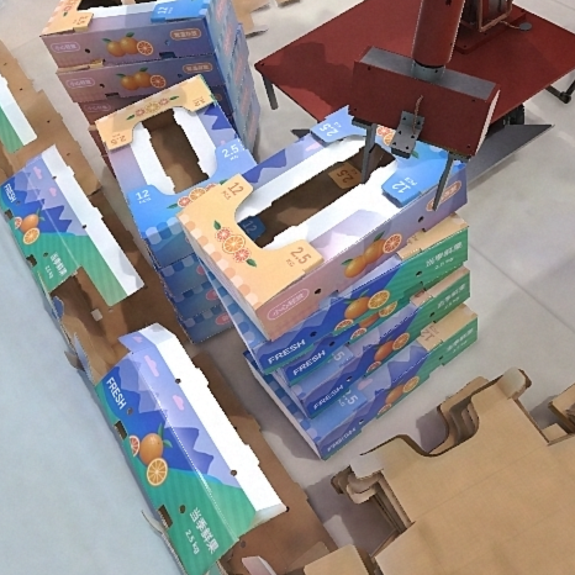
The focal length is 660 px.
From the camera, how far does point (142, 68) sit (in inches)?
60.73

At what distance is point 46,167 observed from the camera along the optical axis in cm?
154.6

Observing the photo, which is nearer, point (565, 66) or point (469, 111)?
point (469, 111)

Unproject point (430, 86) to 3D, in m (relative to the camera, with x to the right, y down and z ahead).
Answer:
(0.159, -0.224, 0.730)

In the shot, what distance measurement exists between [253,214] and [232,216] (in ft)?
0.110

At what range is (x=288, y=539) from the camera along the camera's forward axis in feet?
3.910

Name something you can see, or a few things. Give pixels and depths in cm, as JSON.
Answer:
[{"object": "stack box", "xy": [135, 37], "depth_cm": 147.5}, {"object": "cardboard", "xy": [559, 557], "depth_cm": 94.8}]

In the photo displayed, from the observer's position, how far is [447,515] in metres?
1.009

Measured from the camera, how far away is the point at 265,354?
103.9 centimetres

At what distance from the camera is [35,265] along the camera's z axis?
54.59 inches

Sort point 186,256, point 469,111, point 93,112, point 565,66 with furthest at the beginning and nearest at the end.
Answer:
point 93,112
point 565,66
point 186,256
point 469,111

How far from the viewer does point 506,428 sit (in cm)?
106.8

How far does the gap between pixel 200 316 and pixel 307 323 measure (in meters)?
0.451

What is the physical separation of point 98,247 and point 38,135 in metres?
0.899

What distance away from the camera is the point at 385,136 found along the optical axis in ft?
3.536

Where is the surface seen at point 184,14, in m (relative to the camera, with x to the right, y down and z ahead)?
(-0.224, -0.595, 1.423)

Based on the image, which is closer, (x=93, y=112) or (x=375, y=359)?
(x=375, y=359)

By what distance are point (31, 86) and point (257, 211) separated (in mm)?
1551
